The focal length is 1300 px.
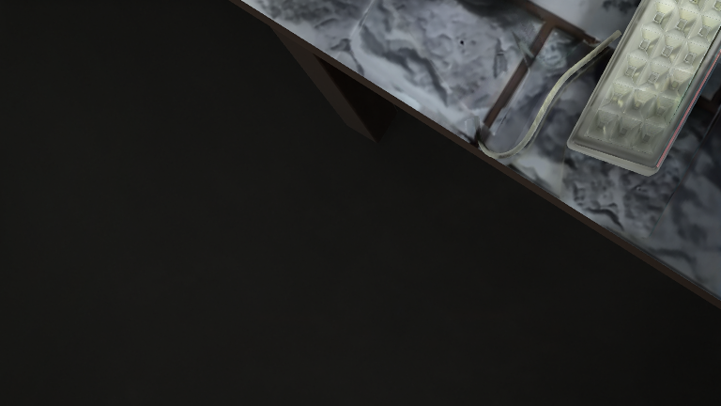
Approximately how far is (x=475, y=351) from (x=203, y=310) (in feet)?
1.01

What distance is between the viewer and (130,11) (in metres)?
1.53

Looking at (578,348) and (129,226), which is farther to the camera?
(129,226)

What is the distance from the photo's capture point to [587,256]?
4.644 ft

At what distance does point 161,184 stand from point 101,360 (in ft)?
0.69

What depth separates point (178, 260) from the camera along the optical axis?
1480 millimetres

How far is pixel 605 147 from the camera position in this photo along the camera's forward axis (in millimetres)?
656

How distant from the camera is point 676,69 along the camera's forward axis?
65.7 centimetres

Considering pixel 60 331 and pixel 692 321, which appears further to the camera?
pixel 60 331

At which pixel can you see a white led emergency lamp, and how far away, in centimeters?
(631, 84), 65.9 centimeters

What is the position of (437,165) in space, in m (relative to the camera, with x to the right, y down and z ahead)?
(0.085, -0.041, 1.453)

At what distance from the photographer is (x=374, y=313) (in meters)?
1.44

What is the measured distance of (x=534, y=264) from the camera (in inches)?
56.00

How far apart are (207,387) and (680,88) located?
904mm

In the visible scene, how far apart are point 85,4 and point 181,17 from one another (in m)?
0.12

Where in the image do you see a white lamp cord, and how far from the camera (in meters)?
(495, 155), 0.684 meters

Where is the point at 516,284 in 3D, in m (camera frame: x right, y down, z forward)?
(0.171, 0.089, 1.422)

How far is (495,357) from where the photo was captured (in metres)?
1.42
